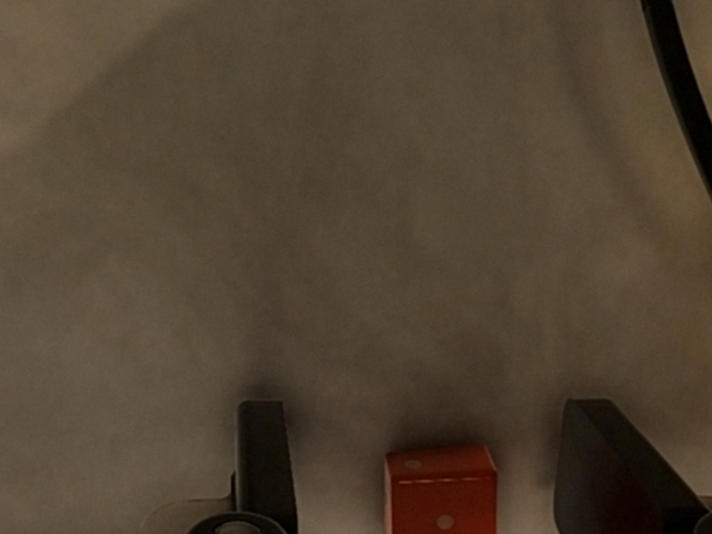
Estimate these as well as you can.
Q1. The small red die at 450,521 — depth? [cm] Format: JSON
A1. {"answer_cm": 16.8}

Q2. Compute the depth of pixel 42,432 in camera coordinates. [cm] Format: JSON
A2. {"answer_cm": 17.5}

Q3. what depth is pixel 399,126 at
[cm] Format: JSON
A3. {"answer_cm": 16.7}

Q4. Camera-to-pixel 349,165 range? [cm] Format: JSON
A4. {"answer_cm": 16.5}

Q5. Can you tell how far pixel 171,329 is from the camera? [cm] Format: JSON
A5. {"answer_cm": 16.5}

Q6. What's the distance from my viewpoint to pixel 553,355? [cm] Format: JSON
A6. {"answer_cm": 17.7}

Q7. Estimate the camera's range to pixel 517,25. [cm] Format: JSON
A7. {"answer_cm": 16.9}

